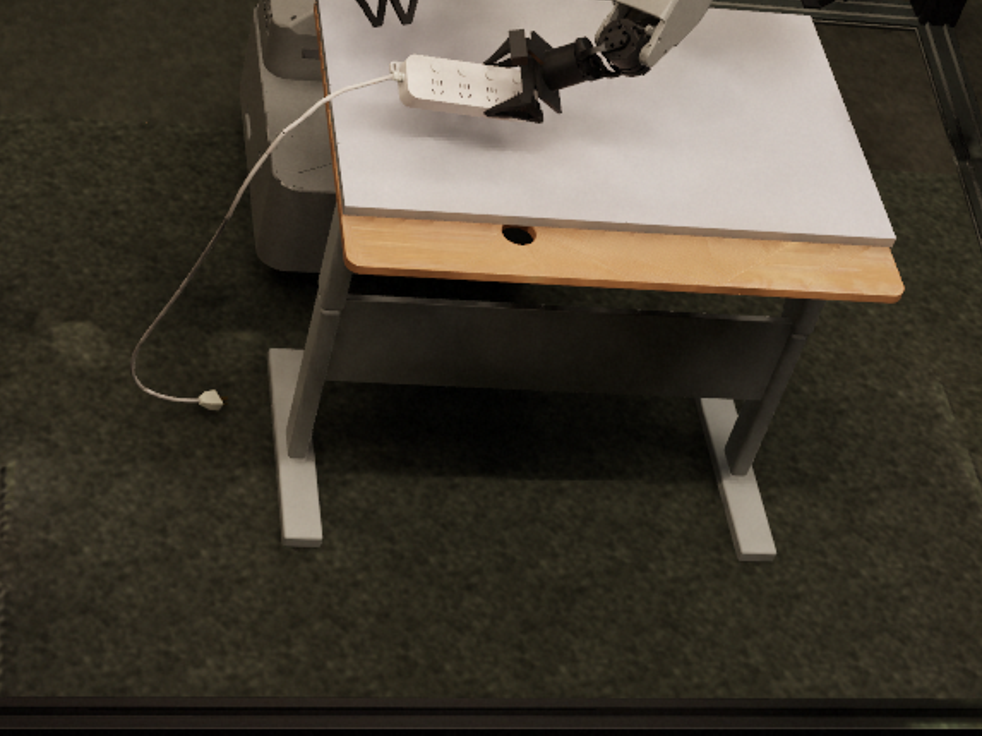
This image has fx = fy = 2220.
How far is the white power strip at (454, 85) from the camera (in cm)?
318.3
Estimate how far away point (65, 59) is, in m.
4.142
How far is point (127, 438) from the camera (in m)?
3.484
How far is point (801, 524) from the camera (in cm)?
358.9
